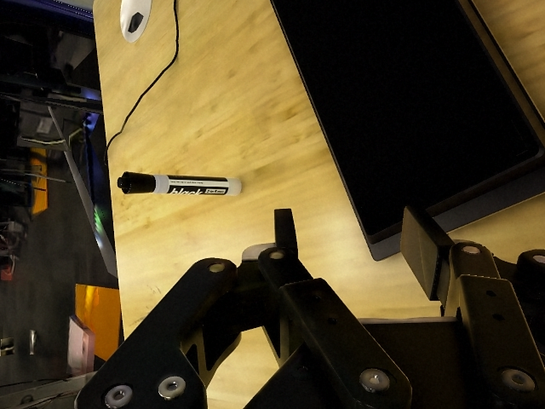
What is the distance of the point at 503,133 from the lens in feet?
0.695

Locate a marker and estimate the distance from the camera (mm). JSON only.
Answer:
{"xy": [171, 185], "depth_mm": 347}

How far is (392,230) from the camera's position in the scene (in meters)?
0.269

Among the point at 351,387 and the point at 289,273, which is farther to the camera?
the point at 289,273

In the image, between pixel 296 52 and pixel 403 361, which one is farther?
pixel 296 52

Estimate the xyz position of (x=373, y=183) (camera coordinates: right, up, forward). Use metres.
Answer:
(0.069, 0.014, 0.276)

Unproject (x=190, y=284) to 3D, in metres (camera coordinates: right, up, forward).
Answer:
(-0.023, -0.022, 0.111)

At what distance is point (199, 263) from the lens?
121 millimetres

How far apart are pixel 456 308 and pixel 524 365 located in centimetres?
3.1

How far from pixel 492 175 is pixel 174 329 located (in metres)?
0.195

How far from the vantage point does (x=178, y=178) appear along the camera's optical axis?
1.159 feet

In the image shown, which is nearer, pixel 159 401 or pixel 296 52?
pixel 159 401

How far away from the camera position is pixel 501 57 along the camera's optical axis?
226 millimetres

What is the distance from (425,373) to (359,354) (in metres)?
0.016

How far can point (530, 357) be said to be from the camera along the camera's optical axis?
7.7cm

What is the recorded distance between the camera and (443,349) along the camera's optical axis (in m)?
0.089

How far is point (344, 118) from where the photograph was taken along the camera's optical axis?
29.3cm
